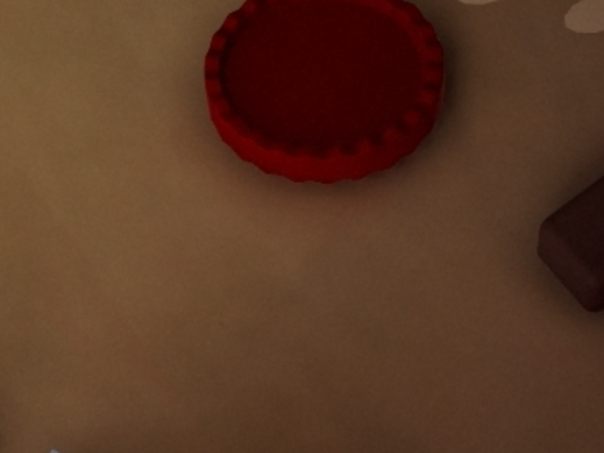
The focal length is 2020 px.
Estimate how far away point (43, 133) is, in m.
0.289
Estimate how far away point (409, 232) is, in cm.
26.8
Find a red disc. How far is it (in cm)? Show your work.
Position in the image: (327, 81)
Edges: (205, 86), (444, 73)
Span in the image = √((444 − 205)² + (86 − 73)²) = 239 px
Actual span ≈ 3.3 cm
Depth = focal length × actual span ÷ span in the image = 2020 × 3.3 ÷ 239 = 27.9 cm
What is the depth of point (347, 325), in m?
0.261
